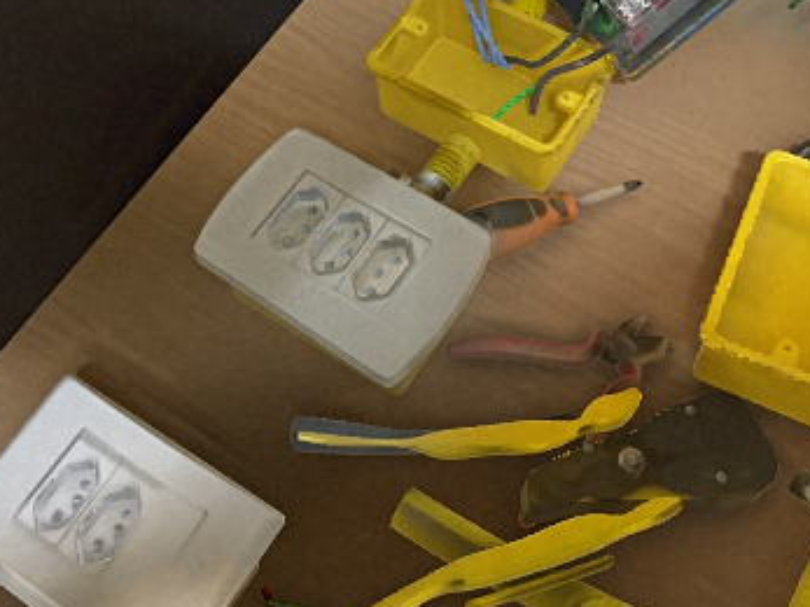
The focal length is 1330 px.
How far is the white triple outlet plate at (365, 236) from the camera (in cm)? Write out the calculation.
Actual size: about 12.2 cm
Edges: (240, 177), (454, 320)
Size in pixels = sqrt((454 - 240)^2 + (320 - 177)^2) = 257 px
Distance = focal length * actual size / size in pixels = 1330 * 12.2 / 257 = 63.1 cm
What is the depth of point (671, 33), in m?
0.64
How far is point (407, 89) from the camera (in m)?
0.65
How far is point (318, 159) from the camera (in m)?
0.62
